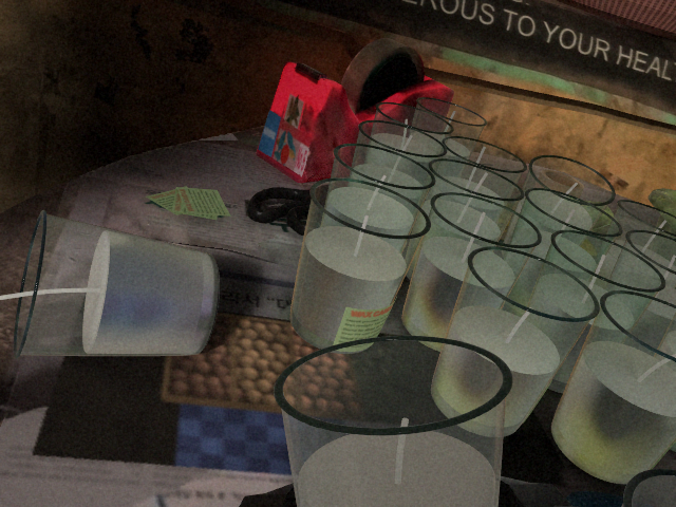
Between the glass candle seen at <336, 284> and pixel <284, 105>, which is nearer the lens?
glass candle seen at <336, 284>

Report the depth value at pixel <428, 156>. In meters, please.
0.480

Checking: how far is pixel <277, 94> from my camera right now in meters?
0.604

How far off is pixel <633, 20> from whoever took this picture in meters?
0.805

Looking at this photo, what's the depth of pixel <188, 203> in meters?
0.488

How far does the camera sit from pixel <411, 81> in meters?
0.673

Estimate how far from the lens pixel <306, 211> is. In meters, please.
0.534

